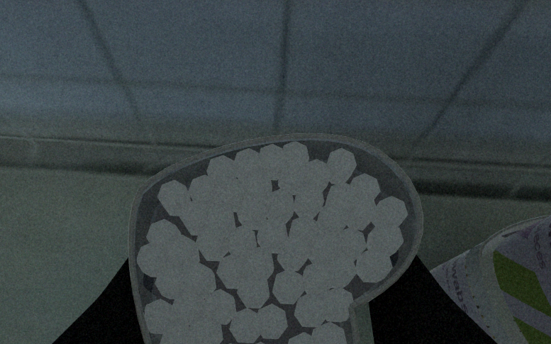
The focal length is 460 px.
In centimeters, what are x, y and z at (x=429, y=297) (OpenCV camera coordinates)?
(2.9, 2.4, 9.0)

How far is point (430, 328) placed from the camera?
8.3cm

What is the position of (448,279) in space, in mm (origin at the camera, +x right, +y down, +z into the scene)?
(73, 45, 201)

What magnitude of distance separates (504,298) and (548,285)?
2.7 centimetres

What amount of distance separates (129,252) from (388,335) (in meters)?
0.063

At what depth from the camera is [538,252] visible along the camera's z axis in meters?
0.131

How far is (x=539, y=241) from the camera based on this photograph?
0.427ft

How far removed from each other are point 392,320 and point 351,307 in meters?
0.032

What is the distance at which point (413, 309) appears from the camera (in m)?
0.089

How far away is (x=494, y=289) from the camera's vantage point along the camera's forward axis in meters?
0.158

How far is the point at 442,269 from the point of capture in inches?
8.24

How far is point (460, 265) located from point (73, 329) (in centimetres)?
15.3

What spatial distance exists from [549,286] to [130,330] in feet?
0.358

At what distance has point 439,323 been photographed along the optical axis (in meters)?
0.084

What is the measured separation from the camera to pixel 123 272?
96 mm

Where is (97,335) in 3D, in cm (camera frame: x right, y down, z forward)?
(-3.1, 2.8, 8.1)

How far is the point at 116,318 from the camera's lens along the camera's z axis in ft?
0.276
